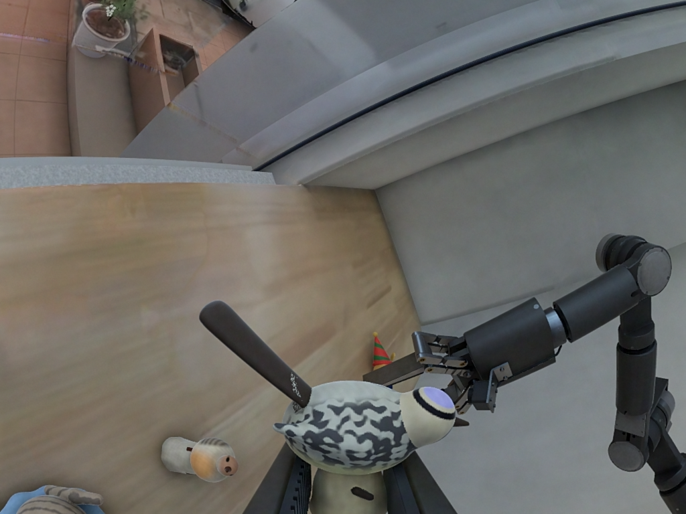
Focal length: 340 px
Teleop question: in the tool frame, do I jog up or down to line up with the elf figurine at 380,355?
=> down
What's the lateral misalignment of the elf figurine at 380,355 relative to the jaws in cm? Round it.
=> right 5 centimeters
